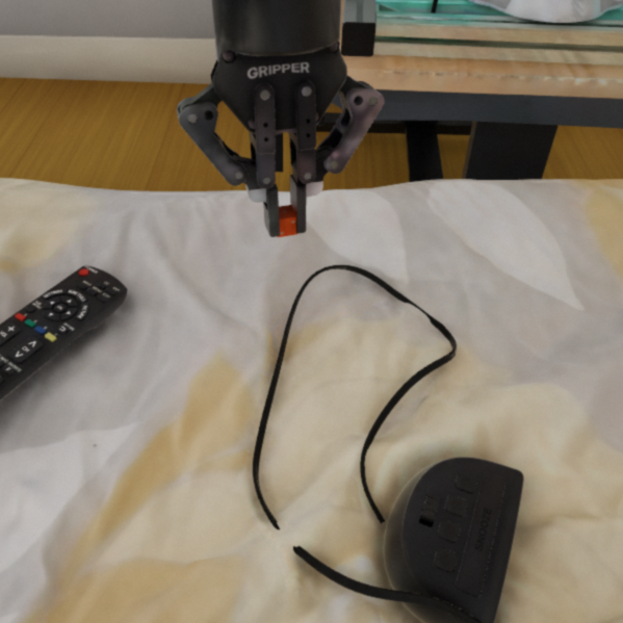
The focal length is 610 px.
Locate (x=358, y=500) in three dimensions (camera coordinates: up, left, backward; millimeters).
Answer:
(-117, -29, -384)

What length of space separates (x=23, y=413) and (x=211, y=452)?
0.448 feet

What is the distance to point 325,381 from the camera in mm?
449

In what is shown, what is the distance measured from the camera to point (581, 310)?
500 mm

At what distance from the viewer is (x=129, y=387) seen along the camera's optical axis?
43.7cm

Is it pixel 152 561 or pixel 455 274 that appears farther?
pixel 455 274

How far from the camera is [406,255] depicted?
0.53 m

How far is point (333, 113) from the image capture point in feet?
6.26

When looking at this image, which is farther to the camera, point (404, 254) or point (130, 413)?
point (404, 254)

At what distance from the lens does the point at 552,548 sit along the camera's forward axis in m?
0.37

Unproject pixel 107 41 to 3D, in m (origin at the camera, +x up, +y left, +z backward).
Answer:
(0.932, 0.703, -2.041)

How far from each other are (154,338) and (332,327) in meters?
0.14

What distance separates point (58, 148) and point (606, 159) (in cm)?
169.2

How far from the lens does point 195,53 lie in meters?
2.07

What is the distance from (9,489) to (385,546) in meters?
0.24

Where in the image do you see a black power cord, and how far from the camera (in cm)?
[426, 371], 42.1 cm

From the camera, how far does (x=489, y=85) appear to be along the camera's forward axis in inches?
28.57

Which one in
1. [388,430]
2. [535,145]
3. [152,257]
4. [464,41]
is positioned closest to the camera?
[388,430]
